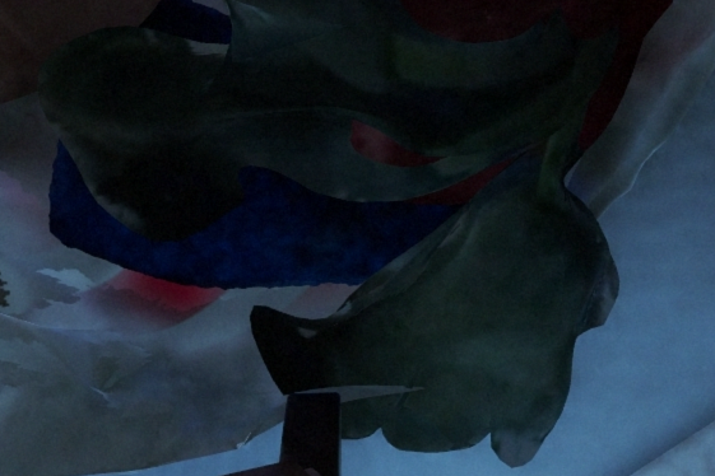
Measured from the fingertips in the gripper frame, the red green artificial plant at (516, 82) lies 0.0 in to the left, 1.7 in up and 2.1 in forward.
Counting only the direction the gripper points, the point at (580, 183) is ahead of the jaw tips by 3.0 in.
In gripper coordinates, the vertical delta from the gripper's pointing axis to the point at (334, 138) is 1.2 in up.
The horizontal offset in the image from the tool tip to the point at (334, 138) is 1.3 in to the left.
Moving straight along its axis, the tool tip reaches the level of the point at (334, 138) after 2.3 in.
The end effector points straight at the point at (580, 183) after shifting 0.6 in to the right and 0.7 in up.
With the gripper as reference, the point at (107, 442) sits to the left.
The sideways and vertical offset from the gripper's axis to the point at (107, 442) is 2.9 in to the left and 0.8 in down.
